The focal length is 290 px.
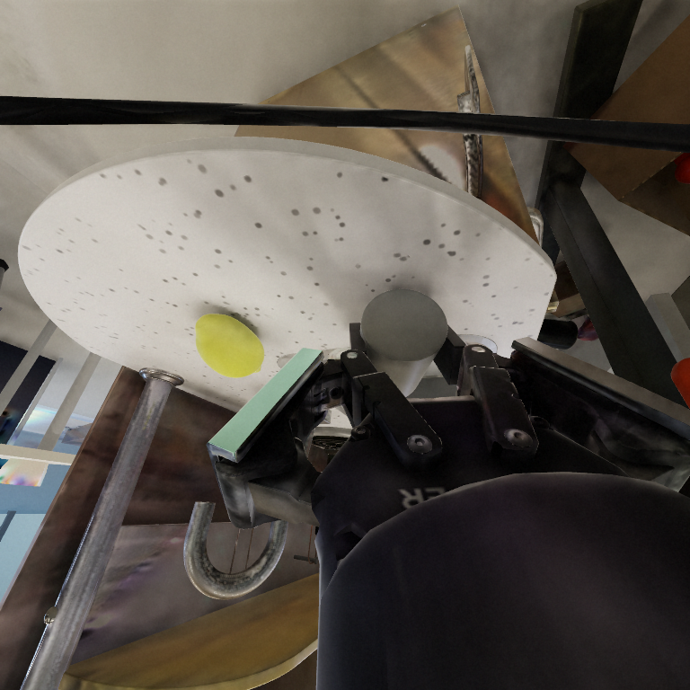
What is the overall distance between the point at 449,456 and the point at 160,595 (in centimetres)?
38.2

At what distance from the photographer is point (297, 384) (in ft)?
0.336

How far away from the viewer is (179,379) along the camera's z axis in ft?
1.065

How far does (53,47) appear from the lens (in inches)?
20.53

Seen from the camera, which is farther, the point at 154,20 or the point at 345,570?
the point at 154,20

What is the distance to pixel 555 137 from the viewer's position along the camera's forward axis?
48 millimetres

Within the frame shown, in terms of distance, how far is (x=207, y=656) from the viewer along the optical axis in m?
0.256

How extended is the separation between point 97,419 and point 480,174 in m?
0.404

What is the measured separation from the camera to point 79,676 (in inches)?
8.45

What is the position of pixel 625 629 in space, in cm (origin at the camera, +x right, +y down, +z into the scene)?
(2.6, 2.6, 2.7)

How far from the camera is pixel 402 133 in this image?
331 millimetres

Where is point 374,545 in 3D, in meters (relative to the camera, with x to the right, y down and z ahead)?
(0.004, 0.030, 0.044)

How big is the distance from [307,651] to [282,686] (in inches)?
6.66

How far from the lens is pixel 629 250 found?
803 mm

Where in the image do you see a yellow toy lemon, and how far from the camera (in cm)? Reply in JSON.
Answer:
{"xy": [232, 360], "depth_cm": 19.7}

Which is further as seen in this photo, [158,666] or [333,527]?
[158,666]

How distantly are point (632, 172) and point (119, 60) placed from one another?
0.913 meters

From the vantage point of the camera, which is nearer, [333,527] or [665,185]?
[333,527]
